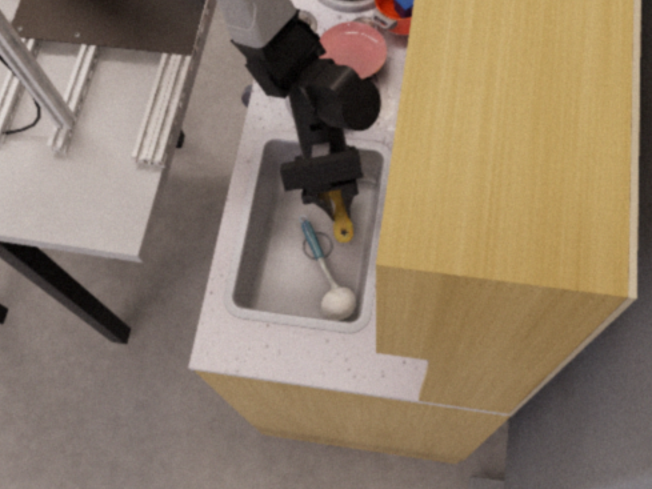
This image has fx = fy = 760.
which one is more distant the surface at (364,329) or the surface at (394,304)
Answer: The more distant is the surface at (364,329).
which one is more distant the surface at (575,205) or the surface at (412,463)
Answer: The more distant is the surface at (412,463).
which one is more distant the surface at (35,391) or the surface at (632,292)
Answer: The more distant is the surface at (35,391).
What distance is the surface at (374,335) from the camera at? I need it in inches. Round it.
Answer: Depth: 36 inches.
